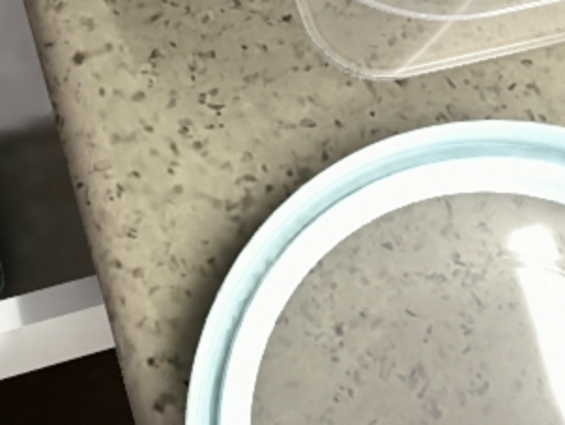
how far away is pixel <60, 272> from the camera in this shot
Roughly 33.6 centimetres
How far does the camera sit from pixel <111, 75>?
Roughly 23.0 centimetres
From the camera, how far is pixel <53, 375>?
Roughly 101.2 centimetres
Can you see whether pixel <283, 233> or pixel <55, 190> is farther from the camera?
Pixel <55, 190>
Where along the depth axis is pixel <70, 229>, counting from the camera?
Roughly 34.4 centimetres
